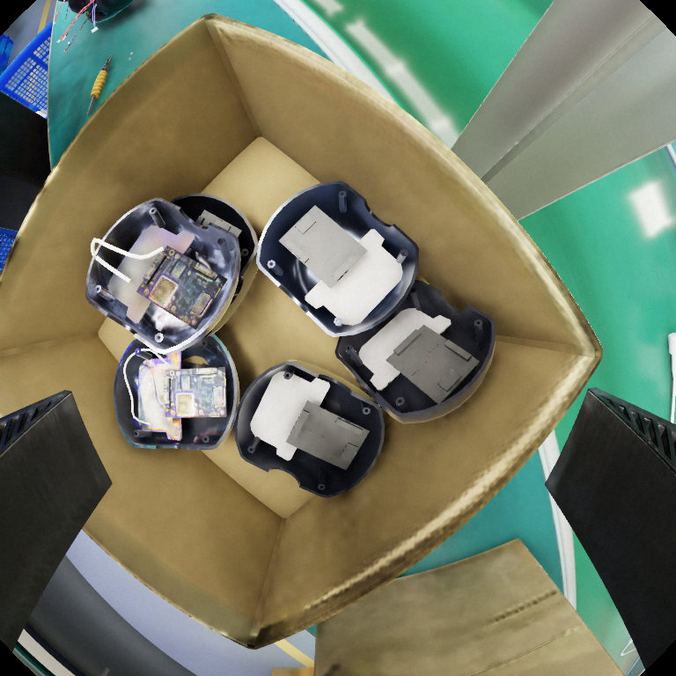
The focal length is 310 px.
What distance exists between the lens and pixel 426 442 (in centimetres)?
19.6

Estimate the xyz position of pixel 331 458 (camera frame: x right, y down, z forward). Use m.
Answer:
(-0.005, 0.096, 0.237)

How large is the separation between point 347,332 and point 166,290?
0.411 feet

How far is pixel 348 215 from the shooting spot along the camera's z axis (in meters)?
0.241

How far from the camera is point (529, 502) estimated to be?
28.3cm

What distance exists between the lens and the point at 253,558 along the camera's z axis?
0.663 feet

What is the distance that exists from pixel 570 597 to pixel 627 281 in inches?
21.04

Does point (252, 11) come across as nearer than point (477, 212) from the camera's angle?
No

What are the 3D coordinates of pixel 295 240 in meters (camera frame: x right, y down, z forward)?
(-0.032, -0.072, 0.223)

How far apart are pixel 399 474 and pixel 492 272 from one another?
139 millimetres

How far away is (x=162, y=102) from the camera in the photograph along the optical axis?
13.3 cm

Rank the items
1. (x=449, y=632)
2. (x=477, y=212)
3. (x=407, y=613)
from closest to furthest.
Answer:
1. (x=477, y=212)
2. (x=449, y=632)
3. (x=407, y=613)

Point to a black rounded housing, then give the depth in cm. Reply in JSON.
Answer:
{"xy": [290, 422], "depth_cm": 24.2}

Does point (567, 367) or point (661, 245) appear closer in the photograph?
point (567, 367)

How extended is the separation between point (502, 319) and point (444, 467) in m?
0.103

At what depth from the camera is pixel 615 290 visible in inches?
10.63

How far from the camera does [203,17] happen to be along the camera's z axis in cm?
9.6

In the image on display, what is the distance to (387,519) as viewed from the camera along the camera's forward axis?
160 millimetres
